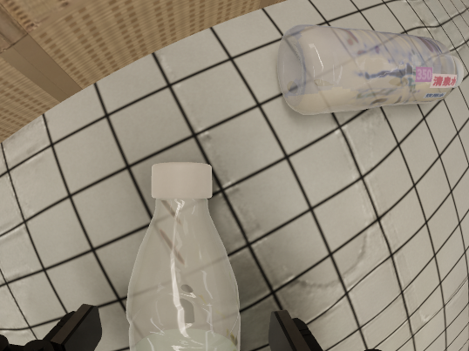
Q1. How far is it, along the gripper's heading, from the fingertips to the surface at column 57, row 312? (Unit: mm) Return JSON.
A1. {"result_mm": 36}

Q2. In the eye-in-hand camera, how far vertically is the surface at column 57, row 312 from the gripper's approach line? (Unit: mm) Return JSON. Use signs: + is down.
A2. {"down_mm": 34}

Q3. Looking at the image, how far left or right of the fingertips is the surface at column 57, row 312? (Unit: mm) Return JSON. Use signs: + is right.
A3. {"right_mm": -100}

